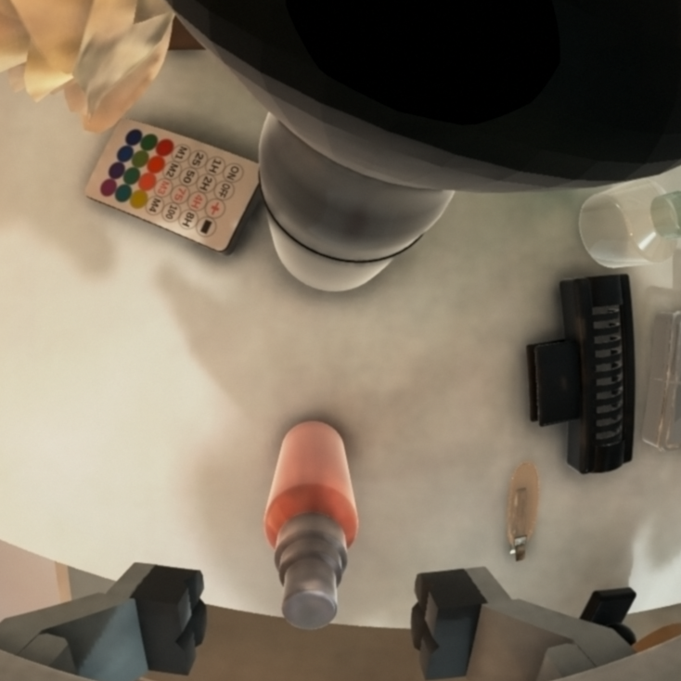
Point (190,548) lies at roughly 7.7 inches from the camera.
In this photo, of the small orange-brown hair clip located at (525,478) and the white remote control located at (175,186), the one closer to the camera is the white remote control.
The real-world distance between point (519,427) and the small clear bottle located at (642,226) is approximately 4.5 inches.
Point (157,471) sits 7.5 inches from the camera.
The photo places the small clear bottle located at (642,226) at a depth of 6.0 inches.
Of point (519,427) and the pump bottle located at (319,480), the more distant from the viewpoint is point (519,427).
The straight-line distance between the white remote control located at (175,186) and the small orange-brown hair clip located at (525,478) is 8.6 inches.
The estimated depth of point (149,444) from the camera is 7.5 inches.
